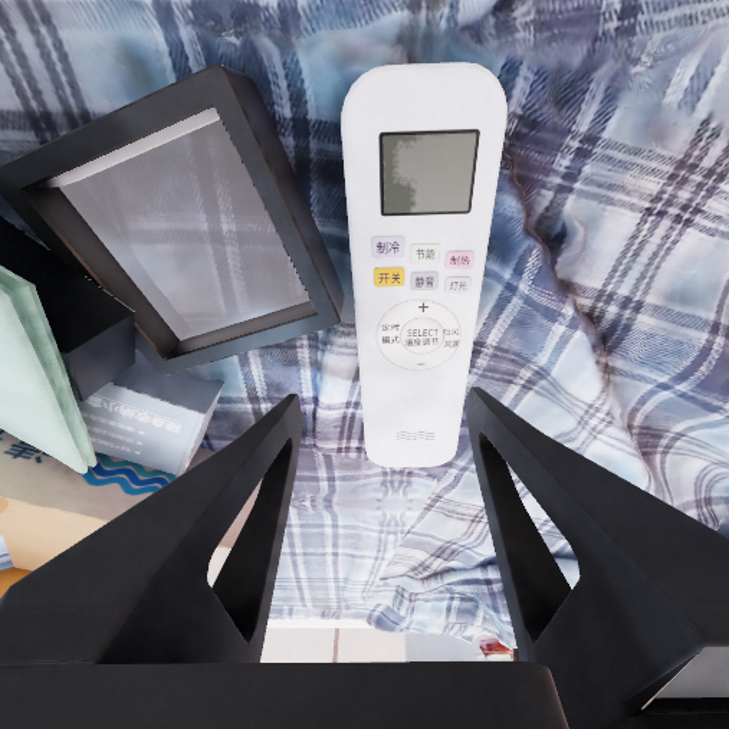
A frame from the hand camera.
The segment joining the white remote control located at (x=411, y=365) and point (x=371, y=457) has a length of 5.6 cm.
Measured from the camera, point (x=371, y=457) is 15.6 cm away.
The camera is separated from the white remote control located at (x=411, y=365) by 12.1 cm.
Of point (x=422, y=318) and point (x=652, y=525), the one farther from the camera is point (x=422, y=318).
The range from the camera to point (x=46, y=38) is 7.8 cm.
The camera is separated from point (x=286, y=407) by 10.4 cm.
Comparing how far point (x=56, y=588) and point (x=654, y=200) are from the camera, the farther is point (x=654, y=200).
